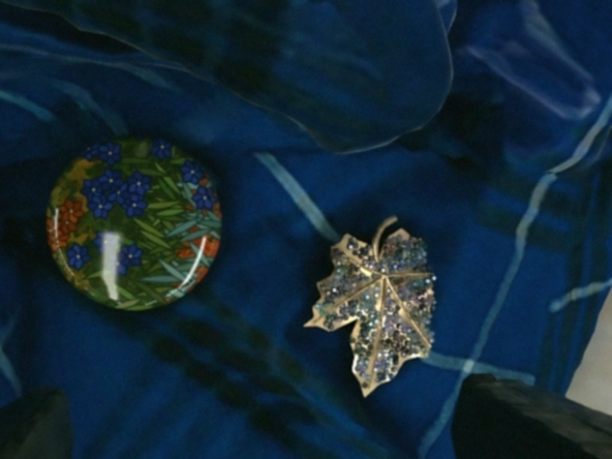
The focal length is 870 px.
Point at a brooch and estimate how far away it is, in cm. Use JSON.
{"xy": [383, 331], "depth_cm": 22.1}
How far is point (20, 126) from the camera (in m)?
0.229
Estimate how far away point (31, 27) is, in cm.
17.0
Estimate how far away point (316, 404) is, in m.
0.219
